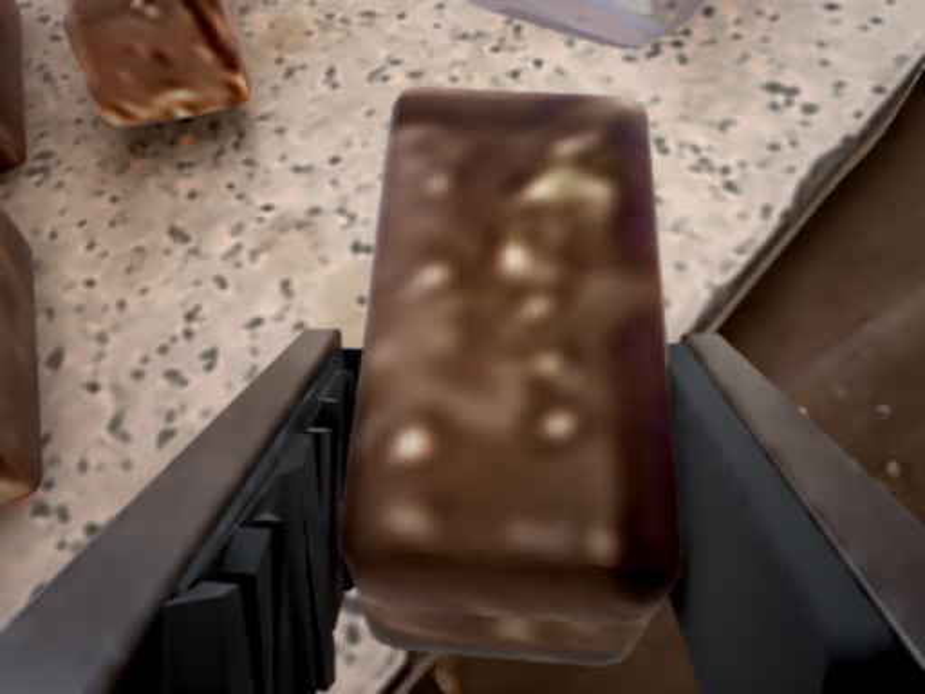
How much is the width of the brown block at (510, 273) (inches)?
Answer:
1.1 in.
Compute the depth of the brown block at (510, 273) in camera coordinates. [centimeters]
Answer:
7.9 cm.
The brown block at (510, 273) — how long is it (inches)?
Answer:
2.4 in.
